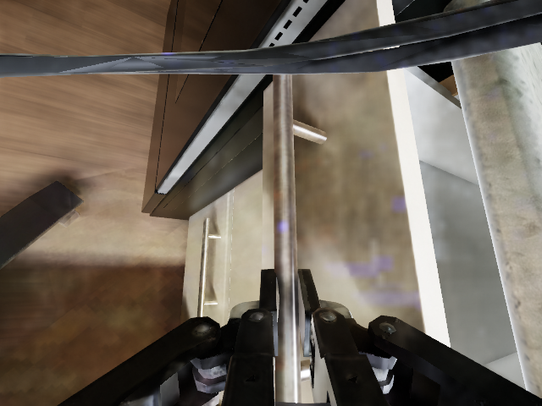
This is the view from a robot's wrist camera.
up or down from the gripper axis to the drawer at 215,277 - down
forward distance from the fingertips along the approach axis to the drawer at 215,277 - 37.7 centimeters
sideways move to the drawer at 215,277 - 12.3 centimeters left
